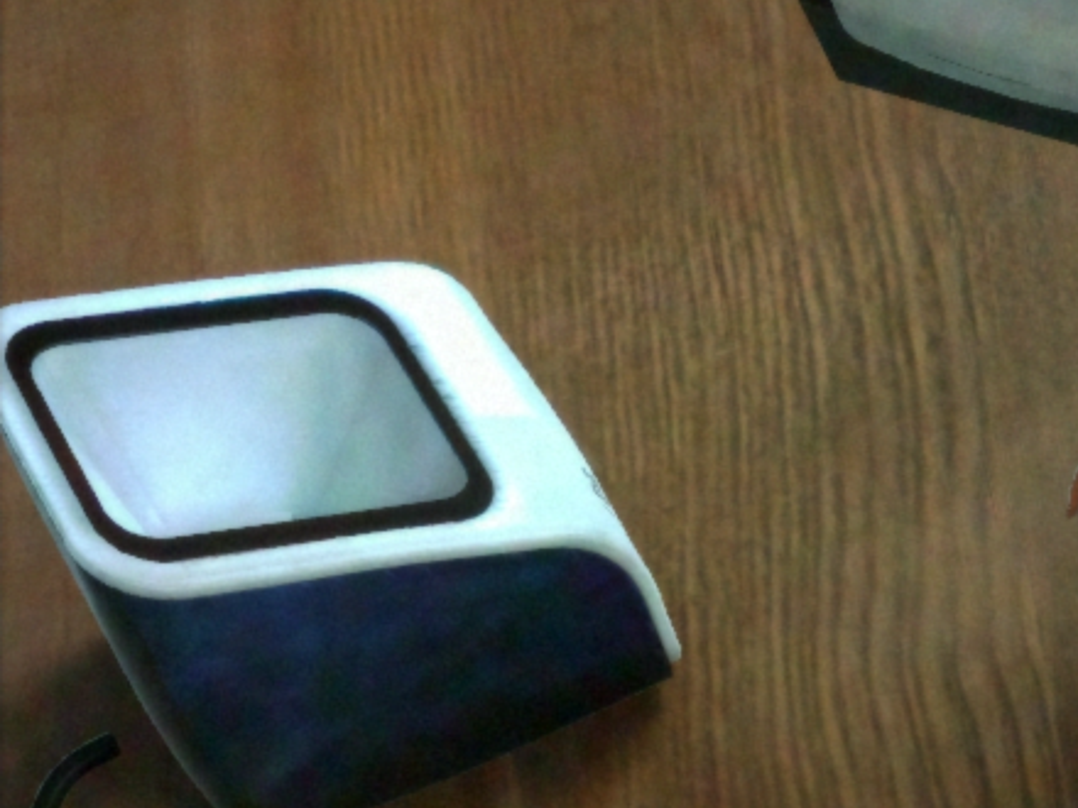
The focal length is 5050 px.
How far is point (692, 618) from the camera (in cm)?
101.5
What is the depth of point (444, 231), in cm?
110.2
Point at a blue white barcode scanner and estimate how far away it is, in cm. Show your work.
Position in the image: (236, 473)
Edge pixels: (205, 279), (465, 771)
Size in the image = sqrt((465 - 205)**2 + (771 - 279)**2) = 556 px
Physical size ~ 10.9 cm
Distance from the camera = focal length * physical size / size in the image = 5050 * 10.9 / 556 = 99.0 cm
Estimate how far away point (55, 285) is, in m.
1.102
